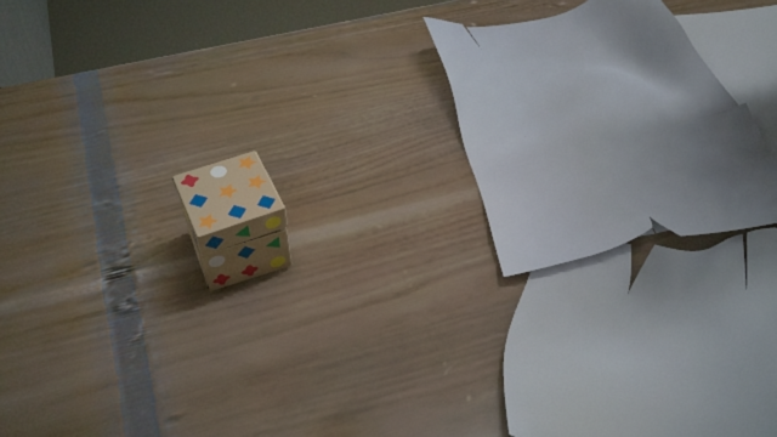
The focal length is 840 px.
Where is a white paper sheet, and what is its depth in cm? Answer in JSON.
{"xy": [600, 117], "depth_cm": 61.5}
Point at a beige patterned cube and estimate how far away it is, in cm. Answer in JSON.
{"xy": [236, 250], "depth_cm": 51.0}
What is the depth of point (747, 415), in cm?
46.6
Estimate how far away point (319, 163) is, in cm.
60.4
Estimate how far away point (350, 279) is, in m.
0.535
